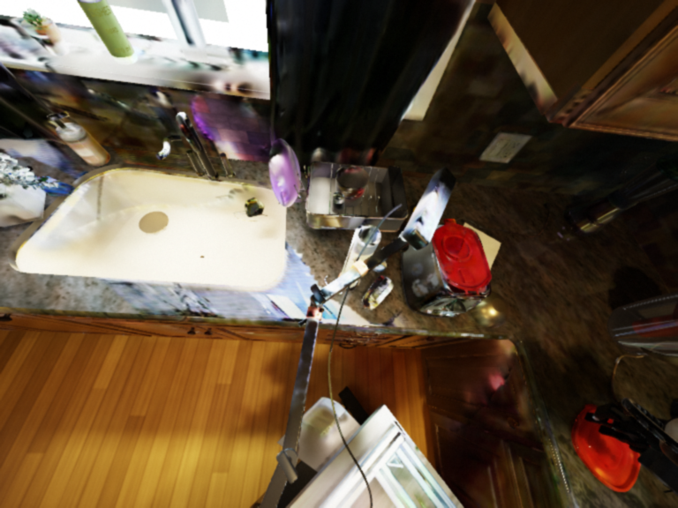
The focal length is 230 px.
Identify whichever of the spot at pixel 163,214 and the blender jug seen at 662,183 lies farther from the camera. The spot at pixel 163,214
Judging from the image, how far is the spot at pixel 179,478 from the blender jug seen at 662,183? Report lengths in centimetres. Roughly 231.1 cm
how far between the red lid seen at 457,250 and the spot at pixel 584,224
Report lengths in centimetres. Roughly 72.9 cm
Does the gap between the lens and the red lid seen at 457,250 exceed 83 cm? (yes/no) No
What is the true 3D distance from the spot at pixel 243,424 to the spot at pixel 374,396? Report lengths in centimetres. Roughly 76.9 cm
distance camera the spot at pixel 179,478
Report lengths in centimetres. Roughly 115.2 cm
